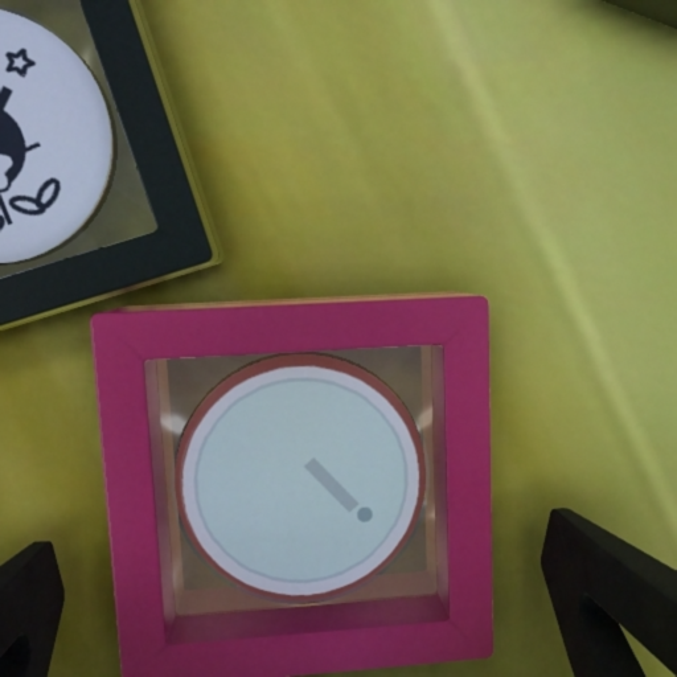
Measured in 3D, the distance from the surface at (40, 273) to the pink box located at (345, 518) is 6.9 centimeters.
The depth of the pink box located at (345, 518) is 11.5 centimeters.
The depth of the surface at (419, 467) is 11.5 centimeters.
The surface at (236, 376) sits 11.1 centimeters from the camera.
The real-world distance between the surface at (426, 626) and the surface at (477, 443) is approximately 3.5 centimeters.
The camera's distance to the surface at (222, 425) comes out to 11.1 centimeters.
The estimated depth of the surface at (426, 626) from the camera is 11.1 centimeters.
